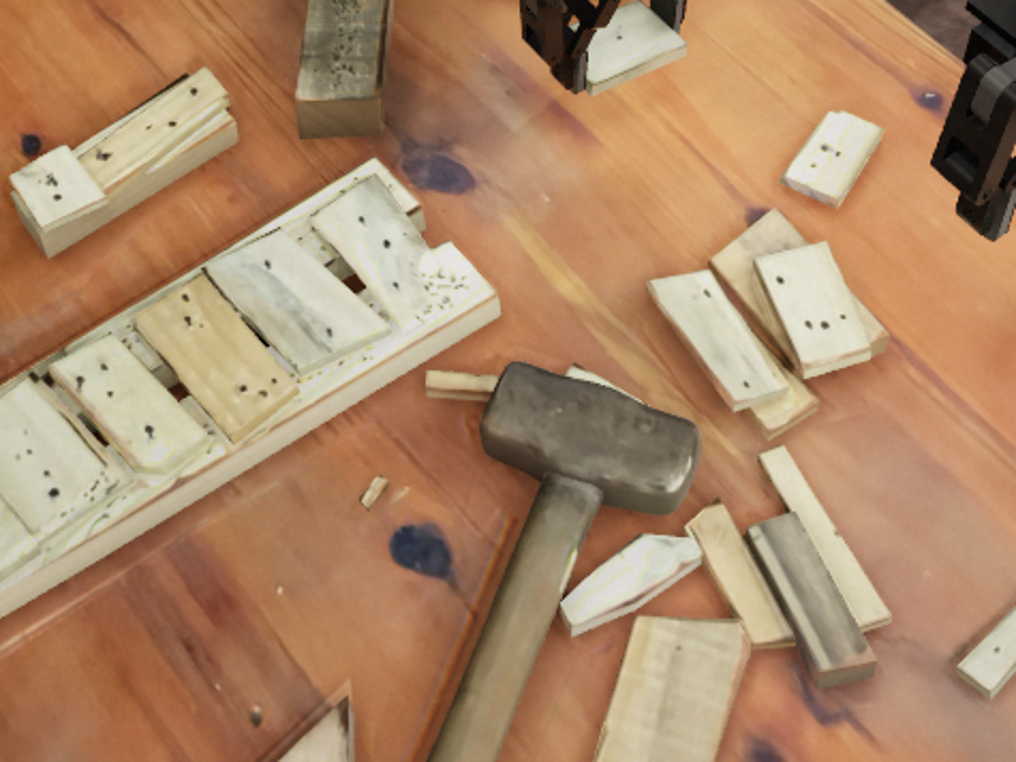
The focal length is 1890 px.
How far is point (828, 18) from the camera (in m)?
1.261
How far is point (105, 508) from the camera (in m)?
1.006
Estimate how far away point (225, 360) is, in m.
1.054
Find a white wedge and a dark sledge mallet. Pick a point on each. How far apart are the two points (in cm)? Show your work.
White wedge: at (632, 581), depth: about 99.9 cm
Dark sledge mallet: at (565, 422), depth: about 101.6 cm
Gap across the image: about 8.8 cm
Depth gap = 101.6 - 99.9 = 1.7 cm
Total distance = sqrt(gap across the image^2 + depth gap^2) = sqrt(8.8^2 + 1.7^2) = 9.0 cm
